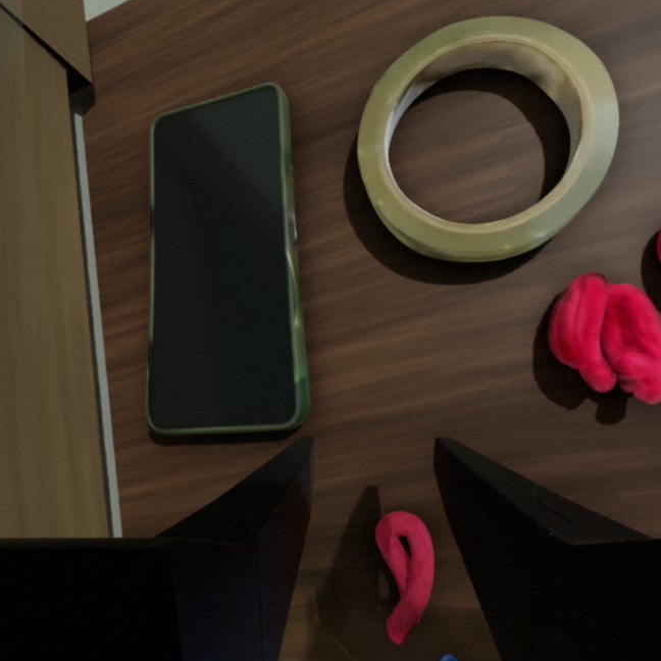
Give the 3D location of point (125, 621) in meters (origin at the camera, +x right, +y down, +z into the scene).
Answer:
(-0.020, 0.028, 0.034)

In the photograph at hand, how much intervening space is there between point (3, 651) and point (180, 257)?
16.0 centimetres

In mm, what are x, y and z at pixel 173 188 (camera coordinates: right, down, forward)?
(-77, -71, 183)

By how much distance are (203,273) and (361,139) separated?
0.094 meters

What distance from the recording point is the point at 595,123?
0.416 feet

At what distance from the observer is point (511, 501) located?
0.062 m

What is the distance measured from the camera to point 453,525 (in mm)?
86

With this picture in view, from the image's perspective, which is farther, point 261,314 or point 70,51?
point 70,51

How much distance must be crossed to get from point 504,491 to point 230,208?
16.0cm

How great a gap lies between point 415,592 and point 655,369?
0.112 meters

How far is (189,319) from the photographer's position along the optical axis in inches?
6.64

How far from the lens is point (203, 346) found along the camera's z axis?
16.4cm

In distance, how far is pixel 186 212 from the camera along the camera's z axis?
178mm

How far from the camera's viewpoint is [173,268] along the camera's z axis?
175mm

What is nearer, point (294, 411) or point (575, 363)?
point (575, 363)

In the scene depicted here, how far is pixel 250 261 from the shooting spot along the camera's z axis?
6.46 inches

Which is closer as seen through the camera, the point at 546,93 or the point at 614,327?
the point at 614,327
